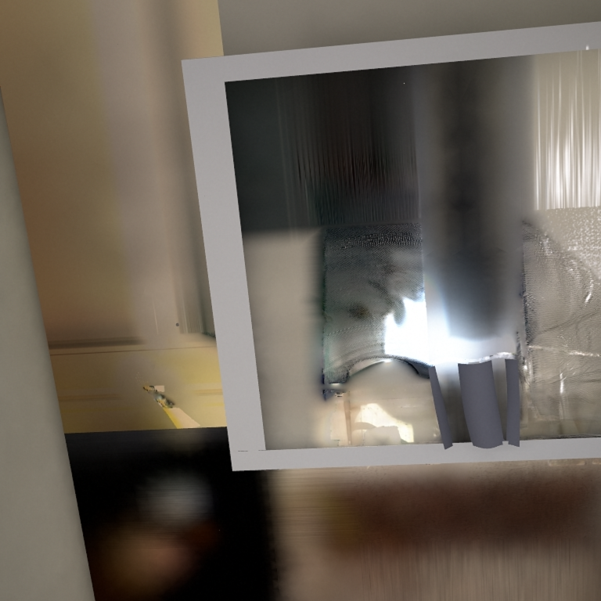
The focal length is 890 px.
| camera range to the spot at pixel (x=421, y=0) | 2.09 m |
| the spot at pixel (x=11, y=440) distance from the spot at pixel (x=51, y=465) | 0.27 m |
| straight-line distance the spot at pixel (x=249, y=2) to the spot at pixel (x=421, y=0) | 0.41 m |
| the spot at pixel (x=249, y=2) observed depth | 2.13 m |
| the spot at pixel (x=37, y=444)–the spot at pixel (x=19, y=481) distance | 0.15 m |
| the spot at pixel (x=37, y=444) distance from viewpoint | 2.50 m |
